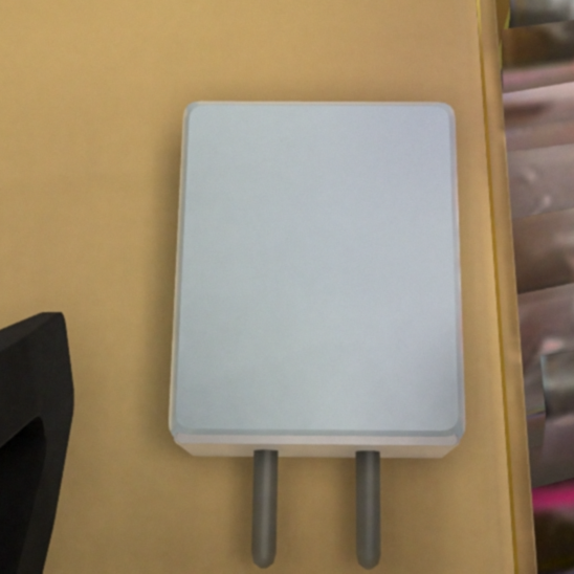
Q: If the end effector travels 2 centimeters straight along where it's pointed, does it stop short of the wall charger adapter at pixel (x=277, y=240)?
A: Yep
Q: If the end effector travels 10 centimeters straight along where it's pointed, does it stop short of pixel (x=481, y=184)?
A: Nope
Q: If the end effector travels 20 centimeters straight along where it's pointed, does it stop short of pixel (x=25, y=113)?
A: Nope
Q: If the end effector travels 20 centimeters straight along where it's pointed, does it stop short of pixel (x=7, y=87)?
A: Nope
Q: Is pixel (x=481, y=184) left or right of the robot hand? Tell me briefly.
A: To reach pixel (x=481, y=184), the hand has to go right.
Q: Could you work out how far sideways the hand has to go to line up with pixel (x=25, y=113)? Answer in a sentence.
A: I need to move sideways to line up with pixel (x=25, y=113), and the move is 5.7 centimeters left.
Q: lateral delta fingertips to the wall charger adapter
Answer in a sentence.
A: In the left-right direction, the wall charger adapter is displaced from the claw by 0.7 centimeters left.
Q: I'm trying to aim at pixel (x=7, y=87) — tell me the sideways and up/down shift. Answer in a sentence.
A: In the wrist camera view, aligning the jaws with pixel (x=7, y=87) takes a move of 6.1 centimeters left and 0.7 centimeters up.
